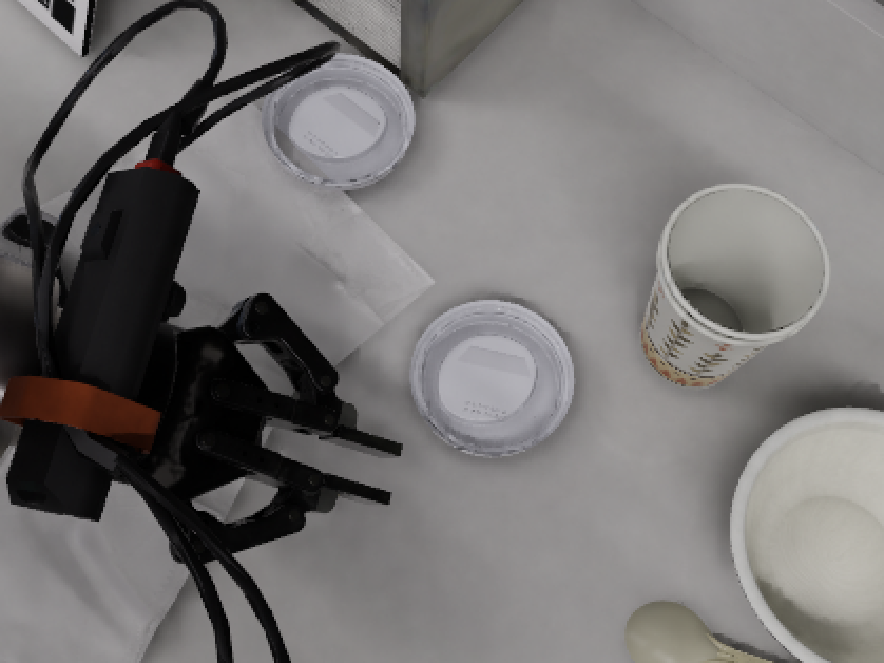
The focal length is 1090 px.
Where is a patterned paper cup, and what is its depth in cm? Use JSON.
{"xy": [771, 269], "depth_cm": 62.4}
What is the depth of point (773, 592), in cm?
62.8
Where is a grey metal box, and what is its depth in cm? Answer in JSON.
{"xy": [446, 15], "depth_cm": 67.0}
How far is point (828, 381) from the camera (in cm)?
68.1
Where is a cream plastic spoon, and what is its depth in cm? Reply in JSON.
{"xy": [657, 651], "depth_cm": 60.4}
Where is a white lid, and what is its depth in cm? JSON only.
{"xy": [482, 385], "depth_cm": 65.3}
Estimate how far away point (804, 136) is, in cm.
74.6
